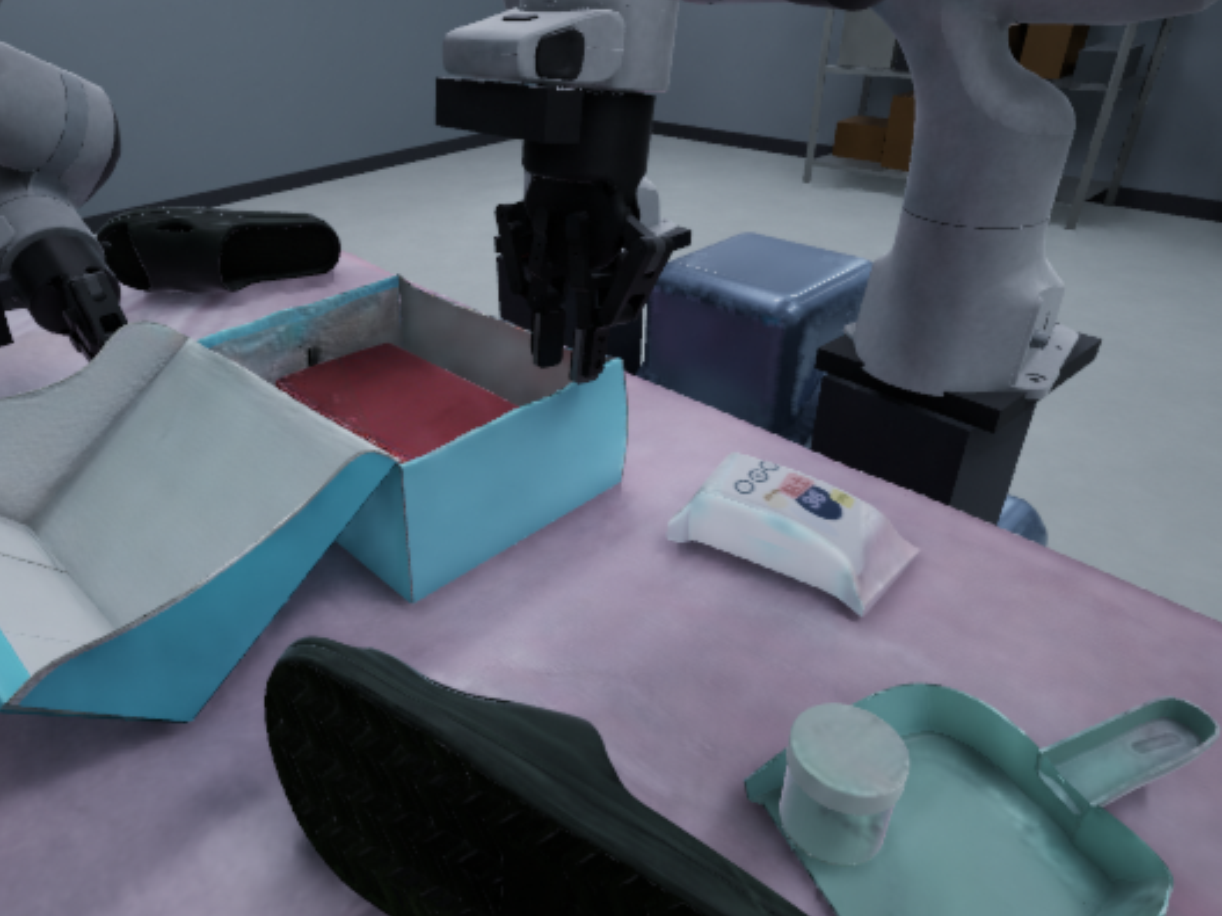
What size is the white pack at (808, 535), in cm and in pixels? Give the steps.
True size ≈ 13.6 cm
Opposite edges: (698, 491), (901, 572)
Size in pixels = √((901 - 698)² + (572 - 491)²) = 219 px
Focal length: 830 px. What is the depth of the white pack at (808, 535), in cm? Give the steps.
Depth = focal length · true size / size in pixels = 830 · 13.6 / 219 = 51.5 cm
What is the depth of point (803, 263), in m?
0.956
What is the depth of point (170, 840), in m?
0.397
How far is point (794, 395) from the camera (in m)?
0.913
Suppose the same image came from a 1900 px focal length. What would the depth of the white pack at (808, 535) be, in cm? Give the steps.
Depth = focal length · true size / size in pixels = 1900 · 13.6 / 219 = 118.0 cm
